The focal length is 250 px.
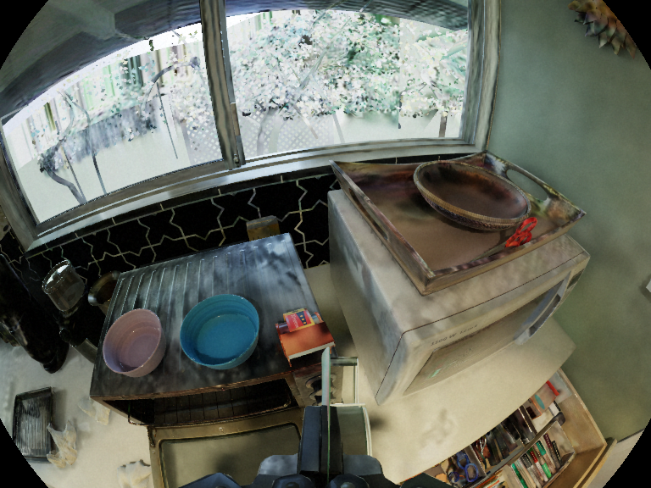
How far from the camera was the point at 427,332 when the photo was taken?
0.914 ft

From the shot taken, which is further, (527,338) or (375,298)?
(527,338)

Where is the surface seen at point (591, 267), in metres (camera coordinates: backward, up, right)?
(-0.418, -0.063, 0.721)

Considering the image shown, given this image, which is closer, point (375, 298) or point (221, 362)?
point (221, 362)

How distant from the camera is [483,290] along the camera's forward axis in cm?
32.0

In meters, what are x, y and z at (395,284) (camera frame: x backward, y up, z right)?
(-0.343, -0.056, 0.098)

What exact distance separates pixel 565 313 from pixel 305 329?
2.639ft

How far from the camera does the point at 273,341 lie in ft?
1.094

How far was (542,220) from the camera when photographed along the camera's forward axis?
0.441 metres

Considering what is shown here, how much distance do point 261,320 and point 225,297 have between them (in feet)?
0.212

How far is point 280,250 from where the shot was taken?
49.0 cm

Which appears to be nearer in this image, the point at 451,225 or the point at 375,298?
the point at 375,298

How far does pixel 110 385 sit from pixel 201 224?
1.441 ft

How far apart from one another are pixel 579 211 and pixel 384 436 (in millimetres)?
654

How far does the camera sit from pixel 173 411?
379 mm

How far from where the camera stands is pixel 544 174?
0.529m

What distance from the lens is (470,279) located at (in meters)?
0.339
